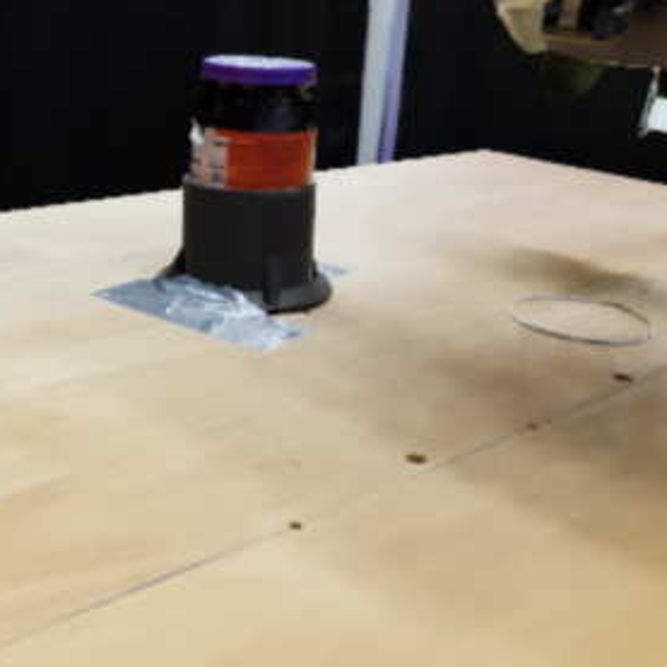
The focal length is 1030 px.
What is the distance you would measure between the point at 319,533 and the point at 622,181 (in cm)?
78.2

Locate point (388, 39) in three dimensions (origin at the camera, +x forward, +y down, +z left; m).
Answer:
(1.297, -0.369, -0.067)

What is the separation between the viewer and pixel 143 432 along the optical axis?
1.397ft

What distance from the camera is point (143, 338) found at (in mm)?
528

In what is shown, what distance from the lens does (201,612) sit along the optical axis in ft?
1.037

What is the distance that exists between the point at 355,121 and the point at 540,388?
89.3 cm

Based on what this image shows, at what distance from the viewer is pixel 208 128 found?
1.861 ft

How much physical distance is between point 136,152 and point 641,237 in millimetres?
557

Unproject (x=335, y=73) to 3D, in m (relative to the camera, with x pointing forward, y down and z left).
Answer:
(1.312, -0.333, -0.001)

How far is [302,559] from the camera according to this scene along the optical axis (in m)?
0.351

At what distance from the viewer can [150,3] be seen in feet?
3.567

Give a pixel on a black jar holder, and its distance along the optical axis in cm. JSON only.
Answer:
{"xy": [232, 241], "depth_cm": 57.8}

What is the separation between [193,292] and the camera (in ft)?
1.929

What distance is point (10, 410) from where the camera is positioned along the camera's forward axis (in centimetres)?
43.1
